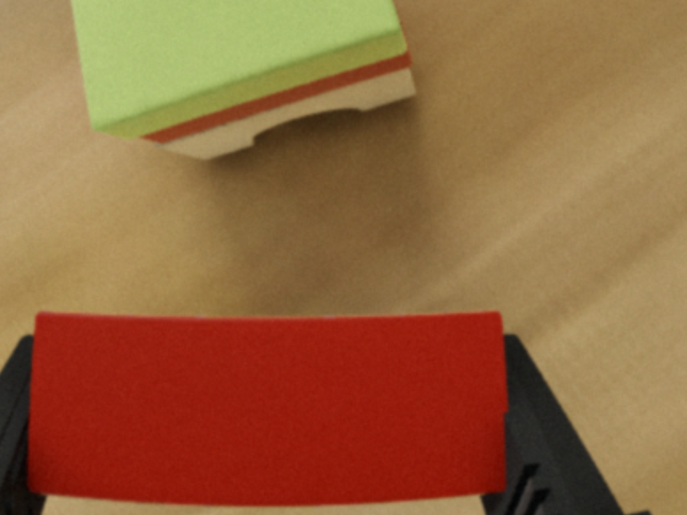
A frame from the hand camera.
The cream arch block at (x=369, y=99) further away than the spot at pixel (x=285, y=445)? Yes
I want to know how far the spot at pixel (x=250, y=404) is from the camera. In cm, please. 7.5 centimetres
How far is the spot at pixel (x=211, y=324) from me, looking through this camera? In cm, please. 7.7 centimetres
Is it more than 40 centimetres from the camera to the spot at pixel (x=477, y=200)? No
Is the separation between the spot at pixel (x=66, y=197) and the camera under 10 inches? Yes
